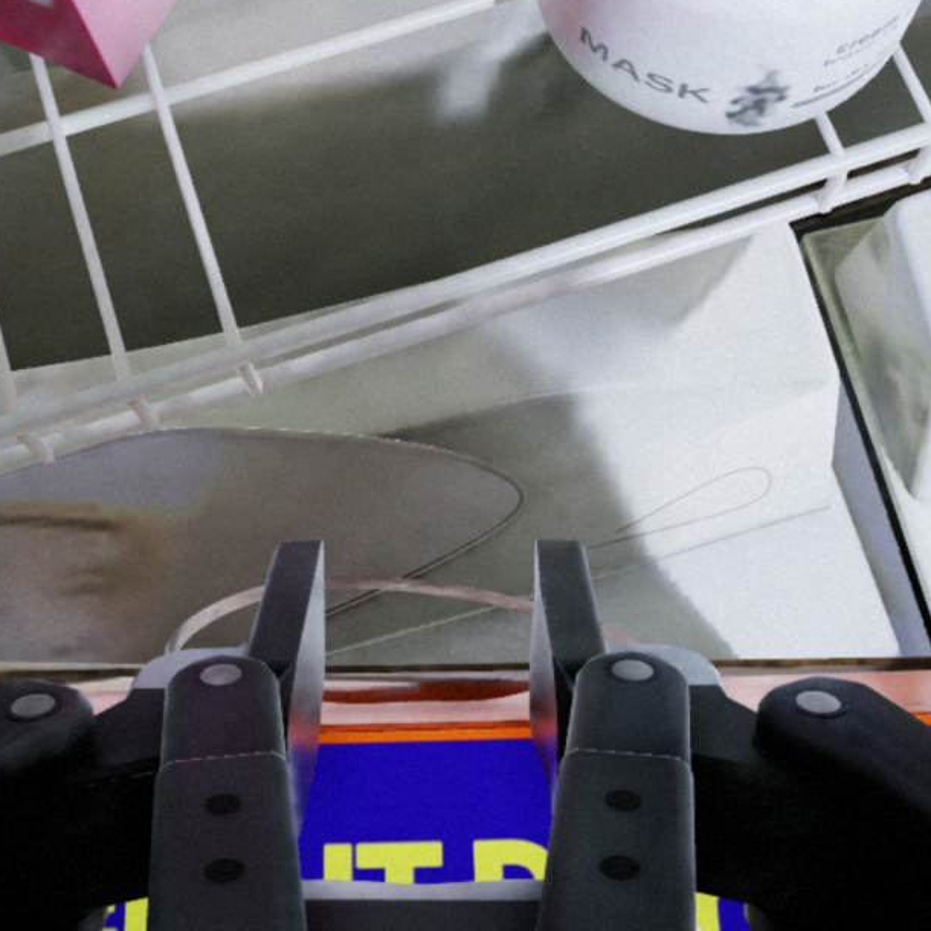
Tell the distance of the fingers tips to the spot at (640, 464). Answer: The fingertips are 39.2 centimeters from the spot at (640, 464).
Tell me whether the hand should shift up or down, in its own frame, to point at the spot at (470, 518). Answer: In the gripper's frame, pointing straight at the spot at (470, 518) requires the gripper to move down.
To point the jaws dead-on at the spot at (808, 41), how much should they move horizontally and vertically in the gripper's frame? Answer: Aligning the claw with the spot at (808, 41) in gripper coordinates takes 8.1 centimeters right and 7.1 centimeters up.
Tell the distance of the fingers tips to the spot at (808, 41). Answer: The fingertips are 17.1 centimeters from the spot at (808, 41).
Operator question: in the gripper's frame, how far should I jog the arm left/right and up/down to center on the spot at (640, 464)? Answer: To line the gripper up with the spot at (640, 464) in its own frame, it should move 8.3 centimeters right and 11.1 centimeters down.
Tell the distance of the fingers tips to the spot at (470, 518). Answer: The fingertips are 37.8 centimeters from the spot at (470, 518).
